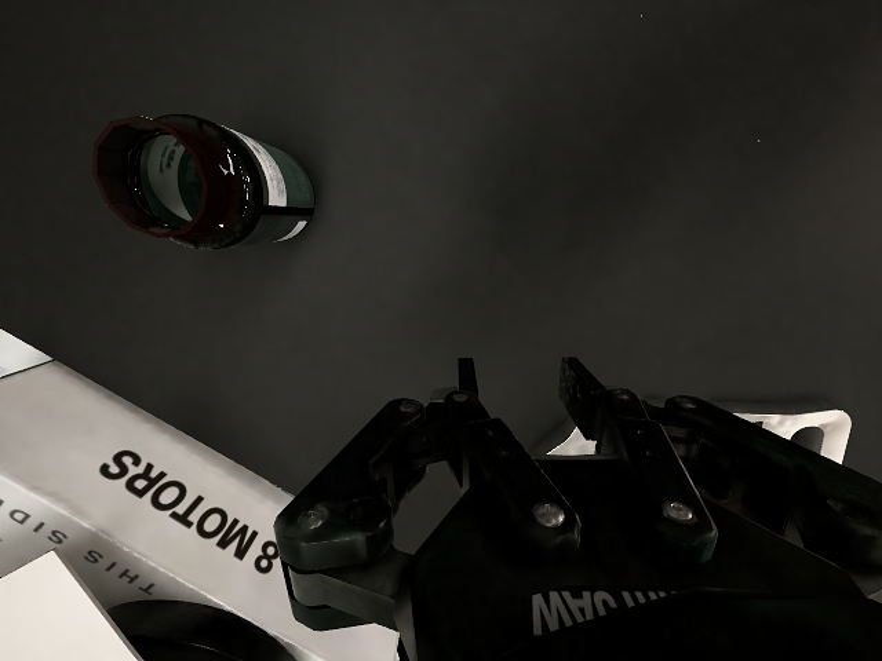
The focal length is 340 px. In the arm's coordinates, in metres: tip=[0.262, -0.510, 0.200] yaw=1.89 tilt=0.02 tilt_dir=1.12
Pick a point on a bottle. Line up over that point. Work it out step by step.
Bottle: pixel (178, 178)
Going straight down, the gripper lands at: (484, 311)
Error right in the picture ≈ -0.189 m
Error up in the picture ≈ 0.099 m
Picture right, in the arm's axes = (cos(yaw), sin(yaw)) = (cos(1.89), sin(1.89)) = (-0.314, 0.949)
Picture up, in the arm's axes = (-sin(yaw), cos(yaw)) = (-0.949, -0.314)
Move = error right × picture right + error up × picture up = -0.189 × (-0.314, 0.949) + 0.099 × (-0.949, -0.314) = (-0.035, -0.210) m
New position = tip + move = (0.262, -0.510) + (-0.035, -0.210) = (0.227, -0.720) m
Length of the move = √((-0.035)² + (-0.210)²) = 0.213 m
Lined up before moving (within 0.02 m)? 0.213 ≥ 0.02, so no
